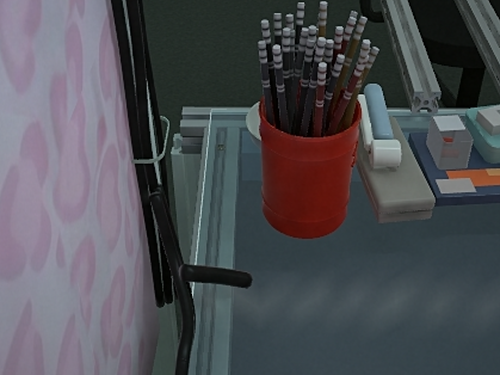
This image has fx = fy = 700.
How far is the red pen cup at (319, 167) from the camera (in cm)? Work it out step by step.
Actual span ≈ 7.9 cm
Edge pixels: (261, 166), (351, 169)
Span in the image = sqrt((351 - 261)^2 + (169 - 166)^2) = 90 px
Distance from the camera = focal length * actual span / span in the image = 700 * 7.9 / 90 = 61.4 cm
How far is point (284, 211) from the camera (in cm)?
62.7
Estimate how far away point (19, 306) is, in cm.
30.4
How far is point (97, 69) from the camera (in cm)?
43.2
